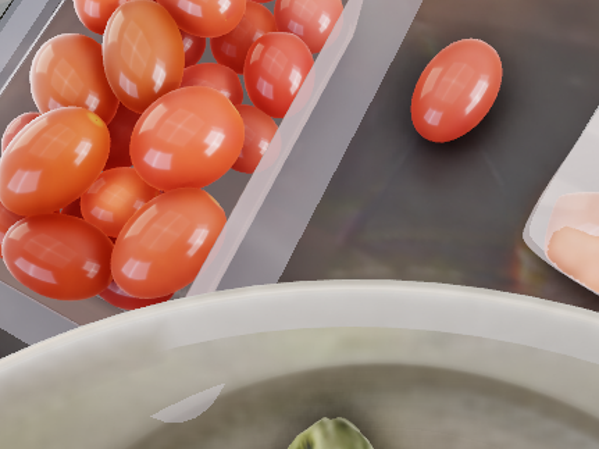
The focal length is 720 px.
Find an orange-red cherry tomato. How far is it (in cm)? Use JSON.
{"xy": [174, 223], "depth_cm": 18.0}
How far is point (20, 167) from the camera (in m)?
0.183
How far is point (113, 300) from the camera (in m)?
0.201
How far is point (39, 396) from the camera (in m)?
0.109
